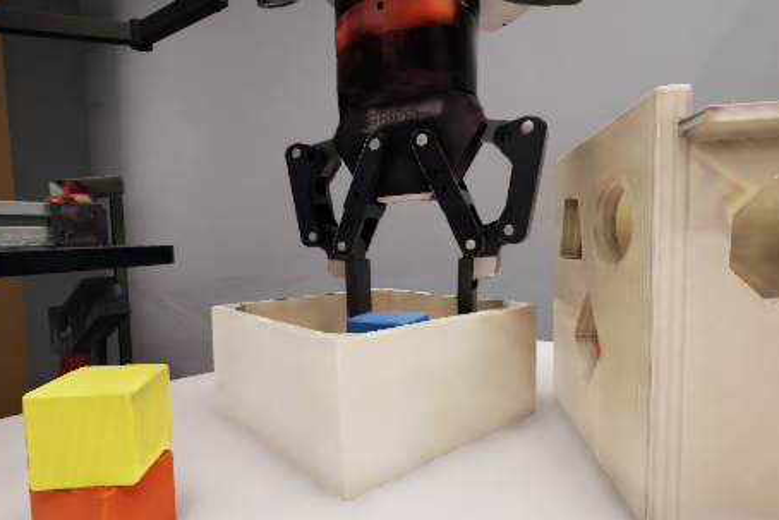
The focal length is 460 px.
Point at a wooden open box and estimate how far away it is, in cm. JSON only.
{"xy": [381, 380], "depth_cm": 17.9}
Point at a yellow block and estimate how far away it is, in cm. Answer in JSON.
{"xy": [88, 409], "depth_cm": 12.9}
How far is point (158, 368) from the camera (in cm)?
15.3
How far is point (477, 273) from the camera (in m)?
0.229
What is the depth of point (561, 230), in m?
0.253
